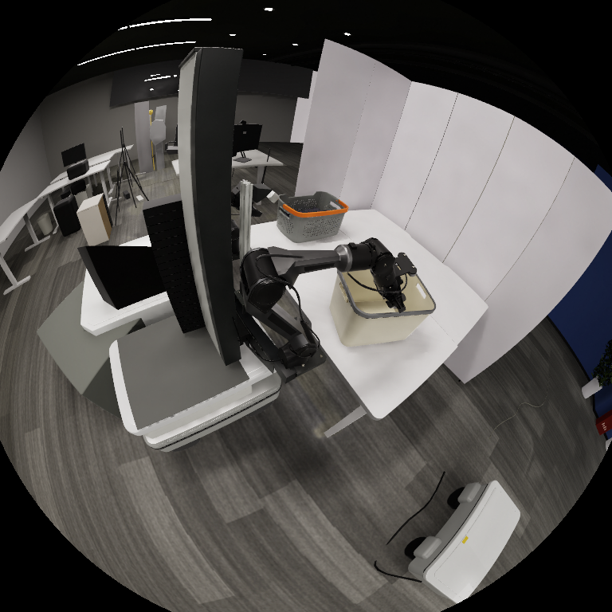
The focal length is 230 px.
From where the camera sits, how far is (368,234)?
4.728ft

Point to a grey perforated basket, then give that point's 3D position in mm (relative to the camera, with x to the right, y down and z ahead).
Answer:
[298, 231], at (-39, -387, 1154)

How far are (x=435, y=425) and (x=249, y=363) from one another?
1.454 metres

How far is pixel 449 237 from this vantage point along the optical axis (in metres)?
1.323

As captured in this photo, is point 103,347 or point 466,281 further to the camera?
point 466,281

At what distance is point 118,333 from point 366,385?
1.263 meters

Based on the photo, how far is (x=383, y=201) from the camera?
1.683 m

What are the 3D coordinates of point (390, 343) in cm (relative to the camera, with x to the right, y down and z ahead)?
(34.3, 15.0, 87.9)

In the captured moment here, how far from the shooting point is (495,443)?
1.260m

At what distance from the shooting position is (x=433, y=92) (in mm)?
897

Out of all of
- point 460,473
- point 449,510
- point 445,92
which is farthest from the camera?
point 460,473

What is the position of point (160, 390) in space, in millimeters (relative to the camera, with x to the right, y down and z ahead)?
(-555, 321, 717)

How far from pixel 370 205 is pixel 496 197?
42.09 inches

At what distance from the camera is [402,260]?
557 mm

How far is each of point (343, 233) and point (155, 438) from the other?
4.983 ft

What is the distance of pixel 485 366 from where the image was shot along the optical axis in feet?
4.590

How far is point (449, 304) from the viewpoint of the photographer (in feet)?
3.675

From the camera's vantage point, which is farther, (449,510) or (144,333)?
(449,510)
